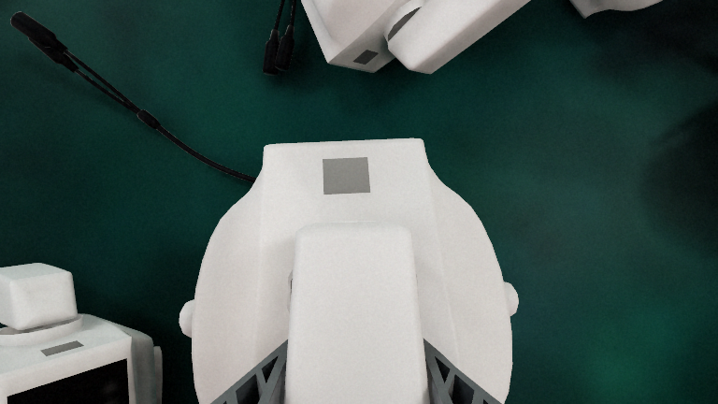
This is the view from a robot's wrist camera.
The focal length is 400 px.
<question>Work out how far point column 357, row 296 is from the black cable at column 51, row 47. Answer in cm. A rough figure will do. Tell me briefly.</question>
<answer>Looks like 34 cm.</answer>
<question>I'm trying to figure out if the black cable at column 51, row 47 or point column 452, row 194 is closer to the camera. Which? Tell me briefly.</question>
<answer>Looks like point column 452, row 194.</answer>
<question>Point column 289, row 165 and point column 452, row 194: distance? Answer in cm. A rough figure will do. Tell me briefly.</question>
<answer>6 cm or so.</answer>
<question>Has point column 700, row 226 got more than 60 cm of space between it and the camera? (Y/N)</question>
<answer>N.</answer>
<question>Which is farther away in this picture, point column 308, row 57 or point column 341, row 28? Tell me briefly.</question>
<answer>That would be point column 308, row 57.</answer>
<question>depth of point column 357, row 296
Answer in cm. A rough figure will do. Tell me briefly.</question>
<answer>9 cm from the camera.</answer>
